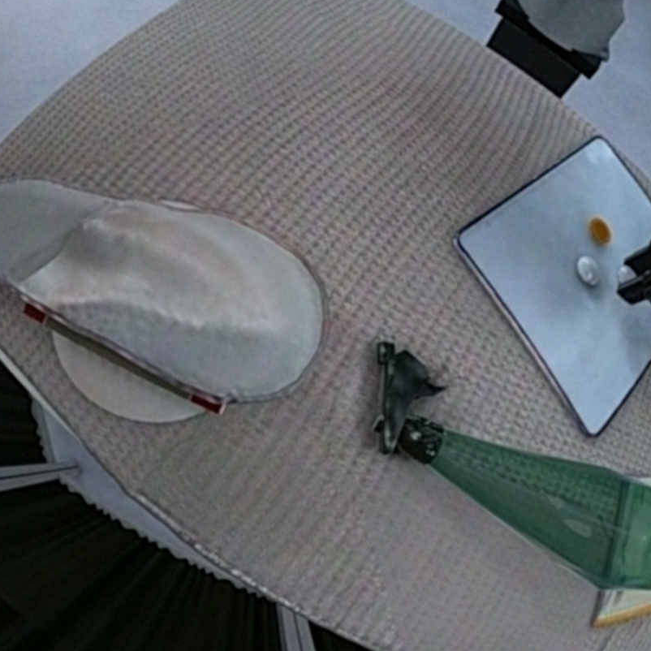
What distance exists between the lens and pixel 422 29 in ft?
1.402

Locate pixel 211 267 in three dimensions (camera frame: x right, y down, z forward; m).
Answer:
(-0.065, -0.033, 0.238)

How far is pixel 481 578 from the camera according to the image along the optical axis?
0.950ft

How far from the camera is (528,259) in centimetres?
35.8

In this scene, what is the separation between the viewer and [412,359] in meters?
0.301

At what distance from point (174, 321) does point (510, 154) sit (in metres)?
0.364

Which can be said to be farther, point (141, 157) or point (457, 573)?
point (141, 157)

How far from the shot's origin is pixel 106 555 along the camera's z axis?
0.588 m

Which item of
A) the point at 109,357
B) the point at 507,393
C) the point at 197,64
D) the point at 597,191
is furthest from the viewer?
the point at 597,191

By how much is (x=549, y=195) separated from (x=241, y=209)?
0.994 ft

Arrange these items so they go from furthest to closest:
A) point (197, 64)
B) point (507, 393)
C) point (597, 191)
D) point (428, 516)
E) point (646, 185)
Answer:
point (646, 185), point (597, 191), point (197, 64), point (507, 393), point (428, 516)

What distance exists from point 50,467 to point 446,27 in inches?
41.71

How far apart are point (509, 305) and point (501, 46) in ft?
1.445

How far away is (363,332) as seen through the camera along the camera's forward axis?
12.78 inches

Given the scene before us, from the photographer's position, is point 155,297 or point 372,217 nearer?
point 155,297

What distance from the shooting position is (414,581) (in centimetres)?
28.3

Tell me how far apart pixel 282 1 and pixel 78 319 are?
433 millimetres

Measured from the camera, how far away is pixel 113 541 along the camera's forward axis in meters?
0.660

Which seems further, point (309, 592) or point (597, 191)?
point (597, 191)

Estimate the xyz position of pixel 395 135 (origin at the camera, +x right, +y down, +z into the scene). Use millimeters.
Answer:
(66, -180, 376)

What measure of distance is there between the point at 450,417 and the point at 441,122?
0.938 ft

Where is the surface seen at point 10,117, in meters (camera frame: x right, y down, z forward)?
(-1.096, -0.715, 1.088)

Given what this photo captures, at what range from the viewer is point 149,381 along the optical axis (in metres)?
0.236
